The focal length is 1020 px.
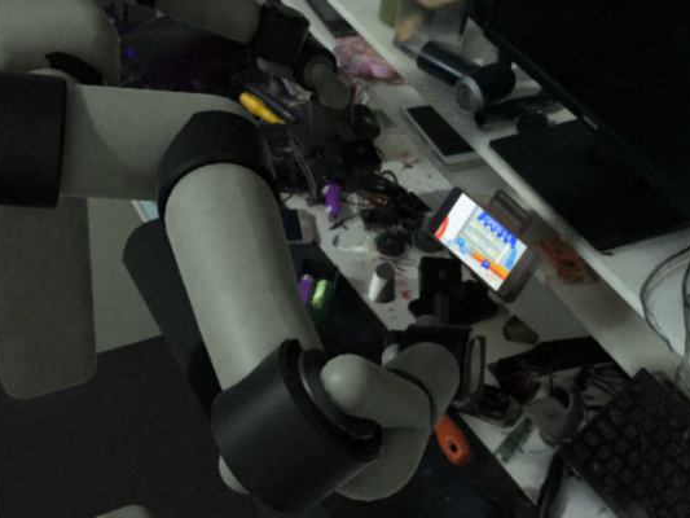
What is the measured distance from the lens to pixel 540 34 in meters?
1.231

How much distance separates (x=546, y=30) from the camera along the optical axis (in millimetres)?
1218

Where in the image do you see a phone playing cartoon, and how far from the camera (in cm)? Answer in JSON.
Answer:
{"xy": [465, 235], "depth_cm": 132.5}

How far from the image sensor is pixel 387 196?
5.018ft

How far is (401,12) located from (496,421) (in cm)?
57.8

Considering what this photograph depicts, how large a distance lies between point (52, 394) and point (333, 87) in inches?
45.10

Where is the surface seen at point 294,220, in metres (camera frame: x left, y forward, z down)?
(0.072, 1.459, -0.054)

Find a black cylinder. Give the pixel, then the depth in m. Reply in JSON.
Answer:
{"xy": [466, 87], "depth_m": 1.322}

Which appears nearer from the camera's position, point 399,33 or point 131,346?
point 399,33

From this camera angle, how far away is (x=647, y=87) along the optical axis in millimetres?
1095

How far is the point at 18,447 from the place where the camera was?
201.6 centimetres

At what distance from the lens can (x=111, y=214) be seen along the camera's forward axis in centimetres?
199.1

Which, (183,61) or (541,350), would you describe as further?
(183,61)

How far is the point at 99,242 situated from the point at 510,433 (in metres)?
1.078

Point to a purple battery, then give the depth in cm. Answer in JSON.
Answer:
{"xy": [337, 215], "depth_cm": 147.2}

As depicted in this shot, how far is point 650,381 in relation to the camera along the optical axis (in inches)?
44.93

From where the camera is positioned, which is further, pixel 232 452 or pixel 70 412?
pixel 70 412

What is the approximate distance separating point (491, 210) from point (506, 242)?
0.180 feet

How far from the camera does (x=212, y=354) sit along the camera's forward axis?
62.8cm

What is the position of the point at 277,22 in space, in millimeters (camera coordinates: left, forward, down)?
(80, 1216, -280)
